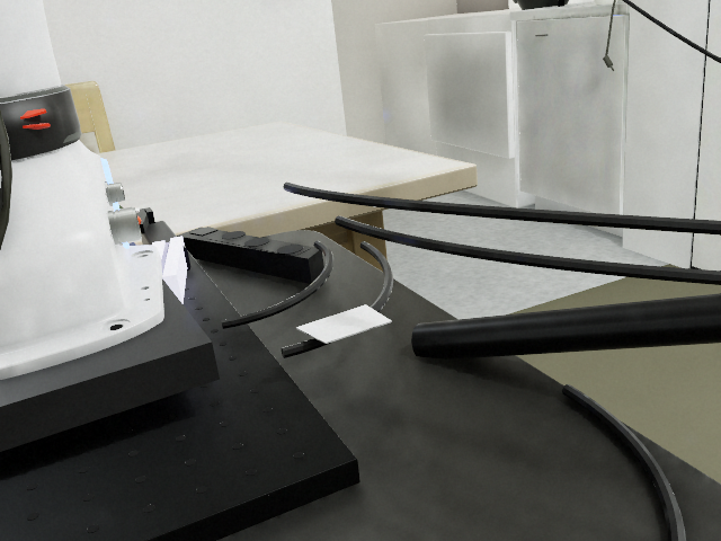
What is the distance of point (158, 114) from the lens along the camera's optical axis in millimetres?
1584

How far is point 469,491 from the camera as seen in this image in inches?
13.22

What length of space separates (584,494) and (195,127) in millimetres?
1465

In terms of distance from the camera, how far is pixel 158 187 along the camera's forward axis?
3.345 feet

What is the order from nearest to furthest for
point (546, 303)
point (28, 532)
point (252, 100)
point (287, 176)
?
point (28, 532) < point (287, 176) < point (252, 100) < point (546, 303)

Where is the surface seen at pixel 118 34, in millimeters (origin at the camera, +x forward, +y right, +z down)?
(1503, -535, -523)

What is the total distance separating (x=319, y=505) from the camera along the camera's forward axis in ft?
1.105

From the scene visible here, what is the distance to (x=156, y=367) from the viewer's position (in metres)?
0.370

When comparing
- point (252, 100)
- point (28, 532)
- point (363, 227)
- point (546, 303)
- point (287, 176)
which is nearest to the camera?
point (28, 532)

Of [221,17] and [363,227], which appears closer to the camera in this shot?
[363,227]

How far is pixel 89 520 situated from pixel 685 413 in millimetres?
1594

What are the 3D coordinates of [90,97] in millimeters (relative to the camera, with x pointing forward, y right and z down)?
(1427, -567, -364)

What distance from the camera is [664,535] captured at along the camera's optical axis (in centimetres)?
29.7

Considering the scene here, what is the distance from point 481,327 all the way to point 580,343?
0.211 ft

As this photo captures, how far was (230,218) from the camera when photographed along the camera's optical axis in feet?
2.661

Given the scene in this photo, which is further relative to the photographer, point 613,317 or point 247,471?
point 613,317

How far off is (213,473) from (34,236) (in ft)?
0.562

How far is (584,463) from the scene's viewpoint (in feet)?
1.140

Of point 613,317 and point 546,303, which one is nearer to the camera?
point 613,317

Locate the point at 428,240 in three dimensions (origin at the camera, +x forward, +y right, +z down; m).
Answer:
(0.397, 0.040, -0.017)

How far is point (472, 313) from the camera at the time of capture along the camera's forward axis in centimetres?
224.9

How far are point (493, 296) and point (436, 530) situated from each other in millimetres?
2088

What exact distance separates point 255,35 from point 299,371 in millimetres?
1334
